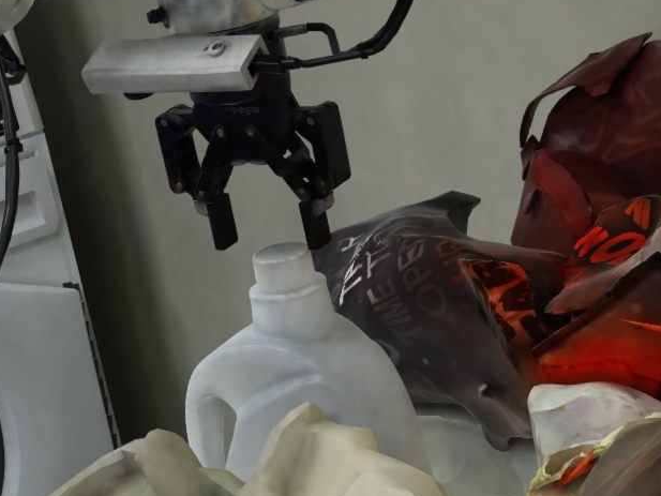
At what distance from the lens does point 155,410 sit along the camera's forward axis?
4.652 metres

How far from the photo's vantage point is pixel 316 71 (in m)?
3.790

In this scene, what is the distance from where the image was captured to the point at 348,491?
7.529ft

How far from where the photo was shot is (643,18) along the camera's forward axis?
3.084 m

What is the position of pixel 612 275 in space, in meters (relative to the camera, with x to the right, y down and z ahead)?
(0.202, 0.020, 2.736)

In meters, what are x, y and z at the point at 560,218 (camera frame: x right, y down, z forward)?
(0.175, -0.023, 2.891)

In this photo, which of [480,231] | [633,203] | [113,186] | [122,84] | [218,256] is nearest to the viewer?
[122,84]

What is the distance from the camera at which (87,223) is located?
183.66 inches

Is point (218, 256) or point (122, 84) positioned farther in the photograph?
point (218, 256)

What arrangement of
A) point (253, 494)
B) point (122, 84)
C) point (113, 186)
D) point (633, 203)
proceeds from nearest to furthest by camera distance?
point (253, 494)
point (122, 84)
point (633, 203)
point (113, 186)

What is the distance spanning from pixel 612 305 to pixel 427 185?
920 mm

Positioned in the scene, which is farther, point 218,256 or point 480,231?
point 218,256

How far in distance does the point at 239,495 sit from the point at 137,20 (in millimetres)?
1908

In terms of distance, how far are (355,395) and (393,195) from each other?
100.2cm

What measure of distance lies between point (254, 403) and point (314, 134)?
8.32 inches

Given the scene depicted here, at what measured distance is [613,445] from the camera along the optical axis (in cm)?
244.3

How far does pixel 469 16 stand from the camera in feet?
11.158

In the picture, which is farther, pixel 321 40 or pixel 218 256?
pixel 218 256

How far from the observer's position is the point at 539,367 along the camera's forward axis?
275.6cm

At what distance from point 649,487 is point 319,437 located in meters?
0.279

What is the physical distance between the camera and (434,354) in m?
2.853

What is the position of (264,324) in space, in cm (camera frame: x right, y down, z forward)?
(-4.8, 5.5, 273.4)

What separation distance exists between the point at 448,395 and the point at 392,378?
0.431 feet
